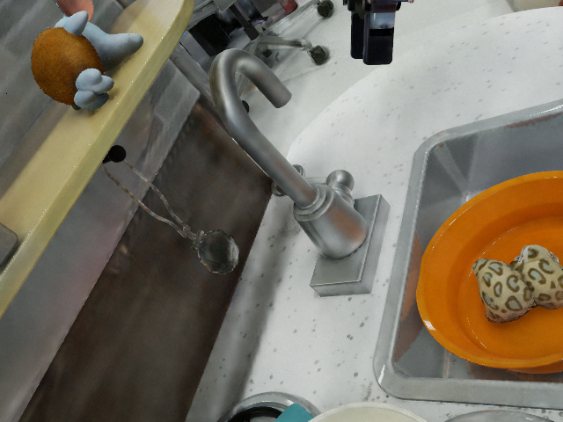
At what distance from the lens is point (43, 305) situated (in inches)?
13.65

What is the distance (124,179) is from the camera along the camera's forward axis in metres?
0.412

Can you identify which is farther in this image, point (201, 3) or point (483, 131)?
point (201, 3)

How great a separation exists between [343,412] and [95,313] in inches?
8.89

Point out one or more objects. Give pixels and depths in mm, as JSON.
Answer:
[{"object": "chair", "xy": [262, 41], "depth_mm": 2232}, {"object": "tap spout", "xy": [259, 69], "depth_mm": 412}, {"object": "faucet", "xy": [337, 222], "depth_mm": 408}]

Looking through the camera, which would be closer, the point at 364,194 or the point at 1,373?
the point at 1,373

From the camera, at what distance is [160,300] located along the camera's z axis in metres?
0.457

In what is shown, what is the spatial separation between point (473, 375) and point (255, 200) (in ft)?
0.948

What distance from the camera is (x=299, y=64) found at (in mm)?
2175

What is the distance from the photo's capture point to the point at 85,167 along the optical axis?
0.780ft

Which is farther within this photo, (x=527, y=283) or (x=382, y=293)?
(x=382, y=293)

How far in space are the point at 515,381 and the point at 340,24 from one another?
6.823ft

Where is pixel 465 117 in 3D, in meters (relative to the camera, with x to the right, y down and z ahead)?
(0.170, -0.086, 0.477)

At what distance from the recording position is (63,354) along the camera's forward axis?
1.256 feet

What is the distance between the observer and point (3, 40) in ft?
1.163

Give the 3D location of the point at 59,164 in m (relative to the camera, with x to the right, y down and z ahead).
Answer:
(-0.108, -0.023, 0.252)

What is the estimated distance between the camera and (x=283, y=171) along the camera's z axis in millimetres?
383

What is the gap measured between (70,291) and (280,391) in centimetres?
17.5
